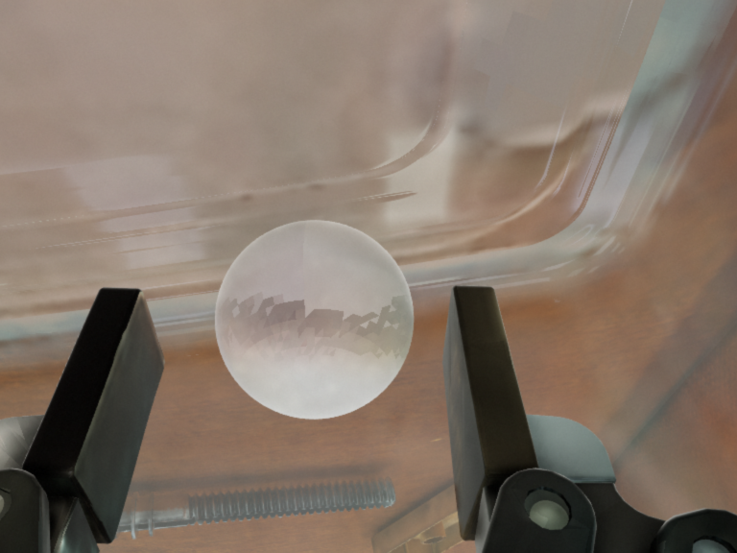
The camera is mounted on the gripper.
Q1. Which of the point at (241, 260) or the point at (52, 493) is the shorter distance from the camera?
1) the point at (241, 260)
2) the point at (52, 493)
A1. 2) the point at (52, 493)

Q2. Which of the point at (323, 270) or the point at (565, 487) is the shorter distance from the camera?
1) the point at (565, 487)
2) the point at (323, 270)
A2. 1) the point at (565, 487)

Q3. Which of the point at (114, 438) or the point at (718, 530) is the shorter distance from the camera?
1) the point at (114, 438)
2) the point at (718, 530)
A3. 2) the point at (718, 530)

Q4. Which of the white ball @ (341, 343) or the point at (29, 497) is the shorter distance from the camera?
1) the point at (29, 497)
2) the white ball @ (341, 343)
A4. 1) the point at (29, 497)

